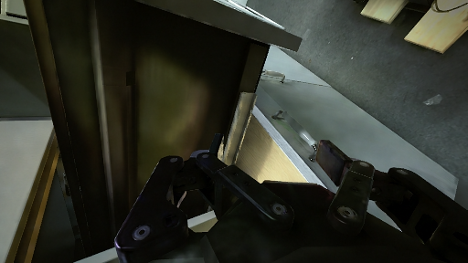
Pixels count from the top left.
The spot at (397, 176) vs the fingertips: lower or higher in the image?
Lower
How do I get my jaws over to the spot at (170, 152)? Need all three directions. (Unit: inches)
Left: 4.8 inches, down: 1.8 inches, forward: 2.2 inches
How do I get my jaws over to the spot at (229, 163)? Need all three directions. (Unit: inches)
Left: 1.7 inches, down: 3.7 inches, forward: 4.3 inches
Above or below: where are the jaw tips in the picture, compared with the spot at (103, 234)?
Above
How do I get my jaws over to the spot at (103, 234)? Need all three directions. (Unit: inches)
Left: 8.6 inches, down: 6.2 inches, forward: 0.7 inches
